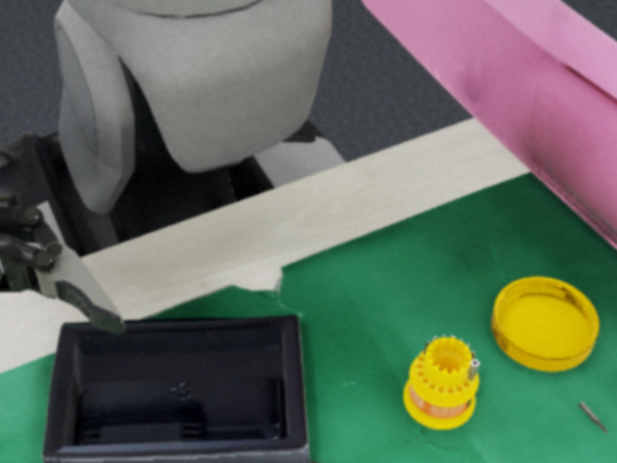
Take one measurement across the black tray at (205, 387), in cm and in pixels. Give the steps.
Real size ≈ 18.0 cm
Endpoints: (48, 405), (305, 394)
Size in pixels = sqrt((305 - 48)^2 + (405 - 394)^2) = 257 px
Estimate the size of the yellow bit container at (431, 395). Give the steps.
Real size ≈ 6.9 cm
Endpoints: (430, 428), (456, 338)
Size in pixels = sqrt((456 - 430)^2 + (428 - 338)^2) = 94 px
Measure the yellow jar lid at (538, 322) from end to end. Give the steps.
Real size ≈ 7.9 cm
Endpoints: (493, 311), (596, 337)
Size in pixels = sqrt((596 - 493)^2 + (337 - 311)^2) = 106 px
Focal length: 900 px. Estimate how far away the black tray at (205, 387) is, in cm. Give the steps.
Distance from the camera = focal length * real size / size in pixels = 900 * 18.0 / 257 = 63.0 cm
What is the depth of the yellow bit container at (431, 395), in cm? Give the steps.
Distance from the camera = focal length * real size / size in pixels = 900 * 6.9 / 94 = 66.1 cm
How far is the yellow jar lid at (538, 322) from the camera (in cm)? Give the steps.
Distance from the camera = focal length * real size / size in pixels = 900 * 7.9 / 106 = 67.1 cm
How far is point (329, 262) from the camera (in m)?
0.746
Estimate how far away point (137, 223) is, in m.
1.222
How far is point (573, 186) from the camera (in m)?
0.707
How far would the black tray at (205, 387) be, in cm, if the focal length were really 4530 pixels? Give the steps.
Distance from the camera = focal length * real size / size in pixels = 4530 * 18.0 / 257 = 317.3 cm
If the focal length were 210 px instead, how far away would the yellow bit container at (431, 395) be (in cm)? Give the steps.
Distance from the camera = focal length * real size / size in pixels = 210 * 6.9 / 94 = 15.4 cm
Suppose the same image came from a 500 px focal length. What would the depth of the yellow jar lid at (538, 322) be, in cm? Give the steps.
Distance from the camera = focal length * real size / size in pixels = 500 * 7.9 / 106 = 37.3 cm
